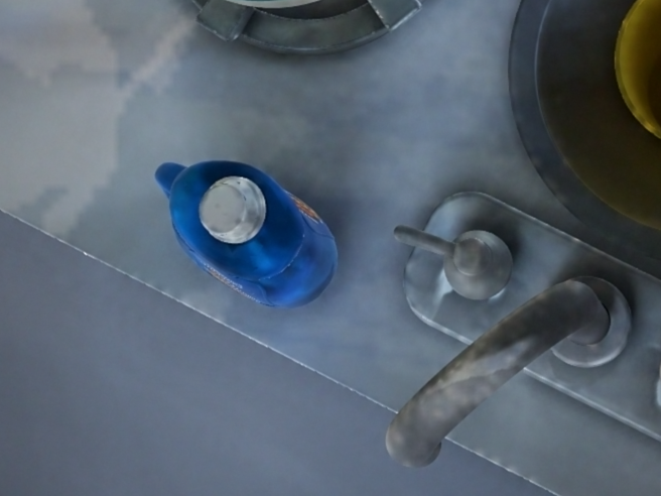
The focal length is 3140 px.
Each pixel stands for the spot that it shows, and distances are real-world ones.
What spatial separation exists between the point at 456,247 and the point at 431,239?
1.1 centimetres

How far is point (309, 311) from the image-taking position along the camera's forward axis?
4.348 feet

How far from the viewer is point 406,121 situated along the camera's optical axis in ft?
4.360

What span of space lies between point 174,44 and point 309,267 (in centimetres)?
13.5

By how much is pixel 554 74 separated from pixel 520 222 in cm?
8.1

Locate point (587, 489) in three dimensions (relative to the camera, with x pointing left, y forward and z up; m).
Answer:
(-0.107, 1.304, -0.100)

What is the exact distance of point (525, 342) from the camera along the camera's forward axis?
1.153m

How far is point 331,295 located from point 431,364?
52mm

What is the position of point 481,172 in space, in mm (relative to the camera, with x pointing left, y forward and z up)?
(-64, 1323, 32)

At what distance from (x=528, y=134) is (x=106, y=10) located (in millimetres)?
190

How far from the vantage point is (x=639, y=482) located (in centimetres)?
130.2

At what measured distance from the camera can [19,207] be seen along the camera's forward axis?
1.345 m

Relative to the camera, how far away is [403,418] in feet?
3.839

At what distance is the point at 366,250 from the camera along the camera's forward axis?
1325mm

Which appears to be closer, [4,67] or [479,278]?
[479,278]

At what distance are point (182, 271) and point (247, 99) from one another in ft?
0.258

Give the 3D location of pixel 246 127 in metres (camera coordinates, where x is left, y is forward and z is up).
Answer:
(0.036, 1.337, 0.051)

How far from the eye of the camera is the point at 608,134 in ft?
4.485

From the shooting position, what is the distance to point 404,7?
130.8 cm
